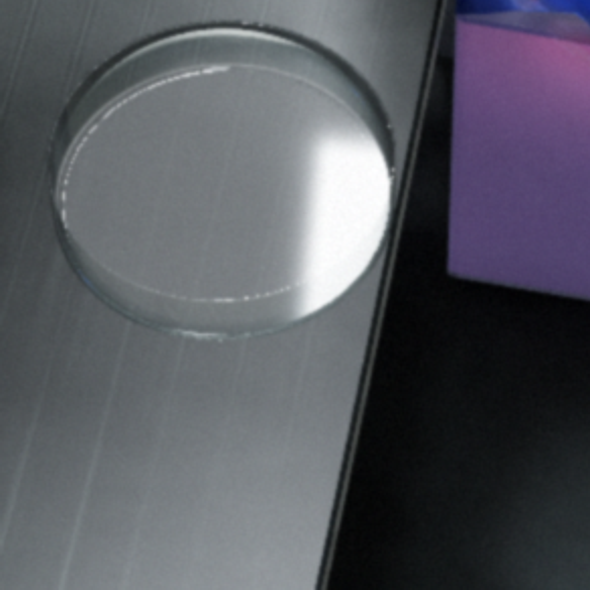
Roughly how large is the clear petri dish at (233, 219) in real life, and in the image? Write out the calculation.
Actual size ≈ 9.1 cm
Opposite edges: (48, 180), (395, 180)
Size in the image = 395 - 48 = 347 px
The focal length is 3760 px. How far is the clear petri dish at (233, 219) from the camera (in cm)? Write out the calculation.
Distance = focal length · actual size / size in the image = 3760 · 9.1 / 347 = 98.6 cm
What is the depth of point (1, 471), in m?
0.934
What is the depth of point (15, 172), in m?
0.986
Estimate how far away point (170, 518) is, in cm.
92.9
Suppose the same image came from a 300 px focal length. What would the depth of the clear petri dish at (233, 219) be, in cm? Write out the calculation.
Distance = focal length · actual size / size in the image = 300 · 9.1 / 347 = 7.9 cm
